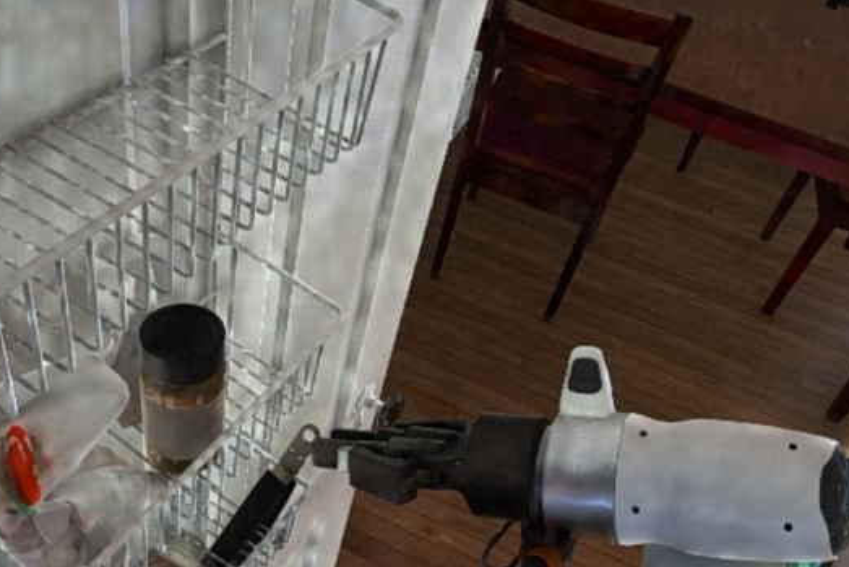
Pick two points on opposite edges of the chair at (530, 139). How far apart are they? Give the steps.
Actual span ≈ 41.0 cm
Edge pixels: (469, 119), (624, 170)
Apparent span = sqrt((624 - 469)^2 + (170 - 119)^2) = 163 px
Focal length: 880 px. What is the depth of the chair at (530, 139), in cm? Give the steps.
Distance = focal length * actual span / apparent span = 880 * 41.0 / 163 = 221.3 cm
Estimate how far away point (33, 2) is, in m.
0.371
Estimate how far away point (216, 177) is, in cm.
33.4
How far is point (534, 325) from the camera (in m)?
2.545
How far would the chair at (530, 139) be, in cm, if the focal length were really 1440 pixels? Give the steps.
Distance = focal length * actual span / apparent span = 1440 * 41.0 / 163 = 362.2 cm
